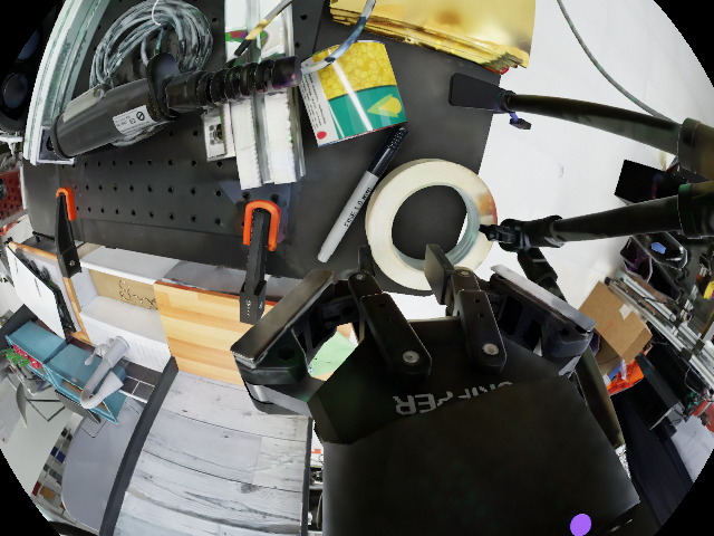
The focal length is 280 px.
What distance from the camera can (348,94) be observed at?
0.135 m

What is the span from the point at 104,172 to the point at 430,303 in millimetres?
1171

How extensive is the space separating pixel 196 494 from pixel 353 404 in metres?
0.519

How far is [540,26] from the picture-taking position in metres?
0.611

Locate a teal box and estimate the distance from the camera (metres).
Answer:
(56, 348), 0.407 metres

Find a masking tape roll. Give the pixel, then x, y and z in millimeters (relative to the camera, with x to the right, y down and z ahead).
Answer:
(481,213), at (104, -45, 211)

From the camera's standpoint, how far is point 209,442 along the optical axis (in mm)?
414

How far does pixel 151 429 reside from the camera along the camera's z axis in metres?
0.384

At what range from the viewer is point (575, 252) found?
1085 mm

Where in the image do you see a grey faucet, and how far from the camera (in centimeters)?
(111, 388), 35.4 centimeters

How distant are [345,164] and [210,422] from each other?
0.556 metres

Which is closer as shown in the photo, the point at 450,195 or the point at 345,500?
the point at 345,500

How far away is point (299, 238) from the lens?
24.1 centimetres

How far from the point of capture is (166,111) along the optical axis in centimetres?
12.4

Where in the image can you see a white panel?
(49,298)

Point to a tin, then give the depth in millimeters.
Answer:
[366,98], 137 millimeters

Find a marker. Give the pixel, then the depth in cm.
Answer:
[391, 143], 19.5 cm

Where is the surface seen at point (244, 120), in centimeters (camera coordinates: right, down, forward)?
(-7.1, -9.4, 14.7)

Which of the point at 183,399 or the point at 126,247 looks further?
the point at 183,399

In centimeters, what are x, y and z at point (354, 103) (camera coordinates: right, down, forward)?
(-0.2, -9.3, 13.7)

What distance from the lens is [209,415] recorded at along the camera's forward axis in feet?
1.531

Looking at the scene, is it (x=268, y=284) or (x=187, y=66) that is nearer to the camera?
(x=187, y=66)

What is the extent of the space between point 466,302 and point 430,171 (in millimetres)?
130
